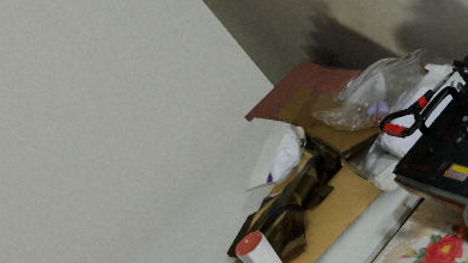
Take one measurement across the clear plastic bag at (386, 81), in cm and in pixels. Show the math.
Actual size ≈ 35.6 cm
Edges: (335, 130), (421, 50)
Size in the image = √((421 - 335)² + (130 - 50)²) = 117 px
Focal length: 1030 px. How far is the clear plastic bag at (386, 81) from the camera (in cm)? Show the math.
Depth = focal length · actual size / size in the image = 1030 · 35.6 / 117 = 313.4 cm
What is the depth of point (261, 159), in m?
3.07
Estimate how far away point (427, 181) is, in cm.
242.6
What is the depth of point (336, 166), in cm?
302.8
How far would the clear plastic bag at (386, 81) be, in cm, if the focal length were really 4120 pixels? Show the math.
Depth = focal length · actual size / size in the image = 4120 · 35.6 / 117 = 1253.6 cm
